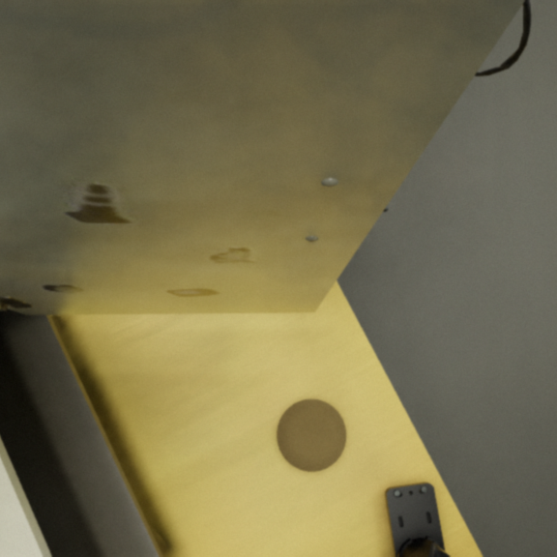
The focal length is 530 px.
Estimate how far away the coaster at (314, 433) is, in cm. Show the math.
True span ≈ 10.1 cm
Edges: (286, 460), (336, 410)
Apparent span = √((336 − 286)² + (460 − 410)²) = 71 px
Depth = focal length × true span ÷ apparent span = 530 × 10.1 ÷ 71 = 75.4 cm
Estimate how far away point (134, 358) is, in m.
0.78
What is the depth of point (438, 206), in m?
1.66
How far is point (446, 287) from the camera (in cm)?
160.9
